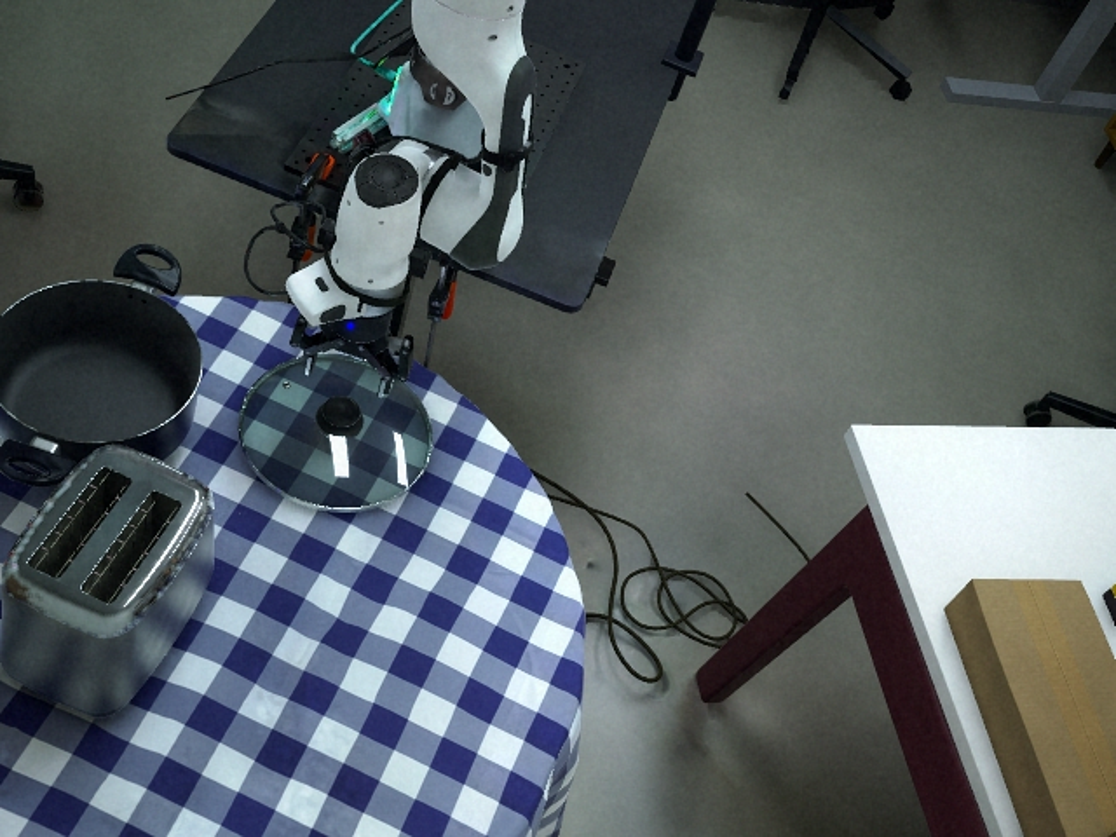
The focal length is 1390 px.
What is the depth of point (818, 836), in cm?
243.8
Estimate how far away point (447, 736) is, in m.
1.566
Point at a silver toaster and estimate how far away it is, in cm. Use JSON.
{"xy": [61, 585], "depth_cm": 135.8}
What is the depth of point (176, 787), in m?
1.455
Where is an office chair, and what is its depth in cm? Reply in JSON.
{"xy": [34, 190], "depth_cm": 280.1}
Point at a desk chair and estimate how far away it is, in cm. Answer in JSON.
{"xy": [1068, 405], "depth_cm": 311.1}
